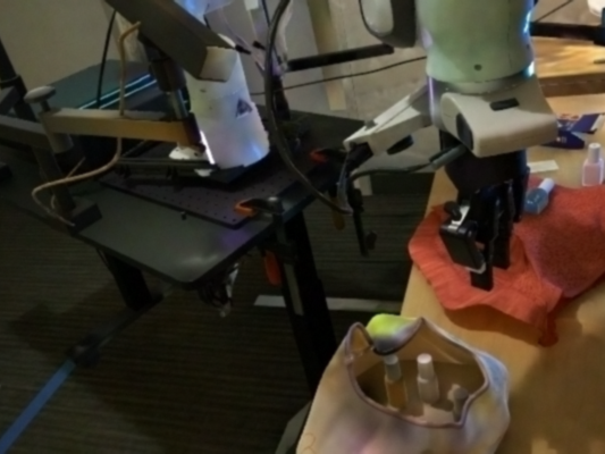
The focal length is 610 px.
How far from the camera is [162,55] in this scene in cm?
54.7

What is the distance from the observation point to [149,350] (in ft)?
6.688

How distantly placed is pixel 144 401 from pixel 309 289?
2.673ft

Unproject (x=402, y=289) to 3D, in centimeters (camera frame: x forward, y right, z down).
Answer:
(204.2, 33.3, 21.0)

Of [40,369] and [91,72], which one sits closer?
[91,72]

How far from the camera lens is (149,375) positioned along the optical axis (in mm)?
1936

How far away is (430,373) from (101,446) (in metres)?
1.388

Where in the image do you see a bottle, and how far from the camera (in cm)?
(426, 377), 62.0 cm

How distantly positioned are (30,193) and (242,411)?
82.1 centimetres

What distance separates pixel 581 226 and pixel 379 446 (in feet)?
1.595

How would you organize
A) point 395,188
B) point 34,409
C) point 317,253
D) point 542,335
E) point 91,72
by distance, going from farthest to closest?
point 395,188
point 317,253
point 34,409
point 91,72
point 542,335

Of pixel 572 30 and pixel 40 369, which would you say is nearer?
pixel 572 30

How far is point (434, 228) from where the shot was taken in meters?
0.952

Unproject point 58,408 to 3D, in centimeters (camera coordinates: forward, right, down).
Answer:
(189.1, -75.3, 55.9)

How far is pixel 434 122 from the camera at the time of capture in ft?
1.758

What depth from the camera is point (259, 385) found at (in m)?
1.804

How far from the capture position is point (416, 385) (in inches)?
26.08

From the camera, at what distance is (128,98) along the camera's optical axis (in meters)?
1.474
